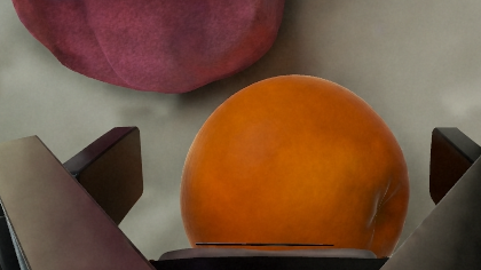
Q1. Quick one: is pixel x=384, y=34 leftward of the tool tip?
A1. no

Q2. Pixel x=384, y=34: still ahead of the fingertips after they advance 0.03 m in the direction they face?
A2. yes

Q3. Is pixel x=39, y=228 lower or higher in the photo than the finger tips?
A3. lower

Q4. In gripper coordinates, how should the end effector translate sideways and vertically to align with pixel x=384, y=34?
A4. right 0.039 m, up 0.031 m

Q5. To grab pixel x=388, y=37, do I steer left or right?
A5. right

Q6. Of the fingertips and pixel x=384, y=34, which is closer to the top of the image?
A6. pixel x=384, y=34

